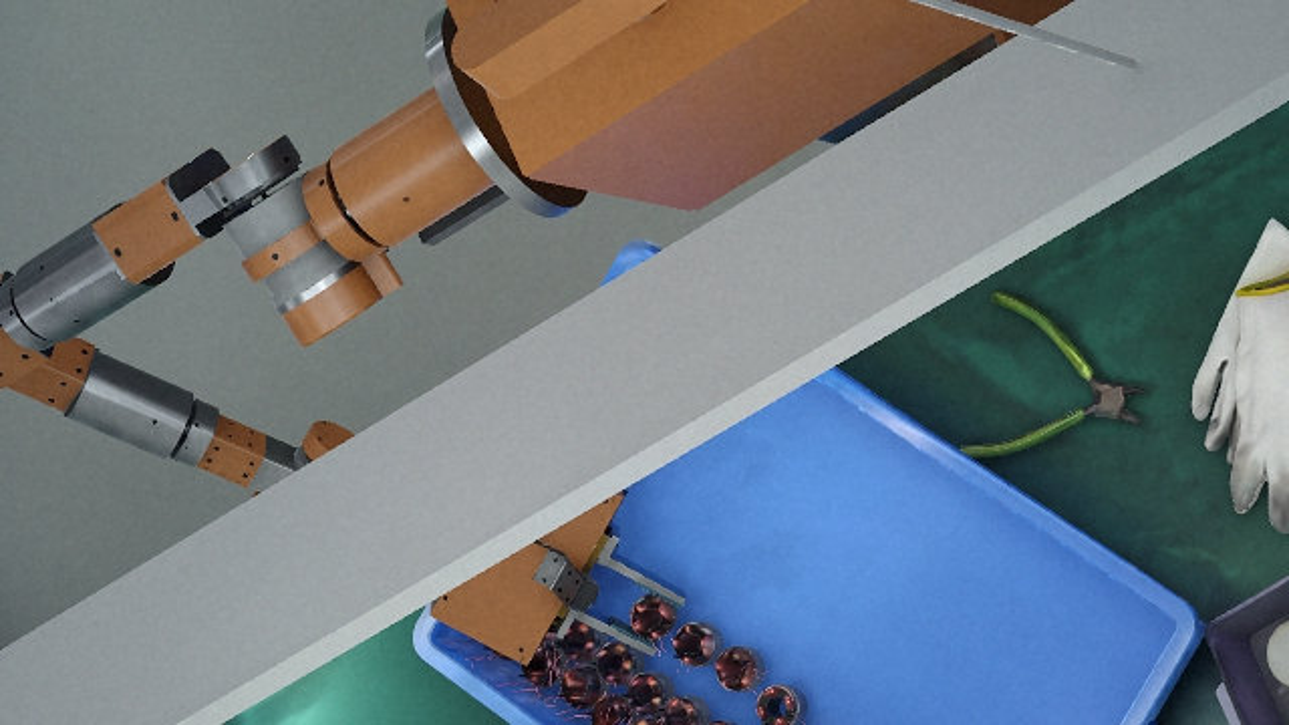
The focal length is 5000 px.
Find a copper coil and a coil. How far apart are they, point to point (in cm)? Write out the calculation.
Copper coil: pixel (651, 609), depth ≈ 394.9 cm
Coil: pixel (643, 697), depth ≈ 396.8 cm
Difference in the image plane ≈ 7.2 cm
Depth difference = 396.8 − 394.9 = 1.9 cm
Total distance = √(difference in the image plane² + depth difference²) = √(7.2² + 1.9²) = 7.4 cm
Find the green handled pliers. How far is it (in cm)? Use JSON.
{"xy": [1112, 395], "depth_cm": 380.8}
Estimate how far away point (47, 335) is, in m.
3.70
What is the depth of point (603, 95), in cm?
335.3
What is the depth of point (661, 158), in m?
3.46
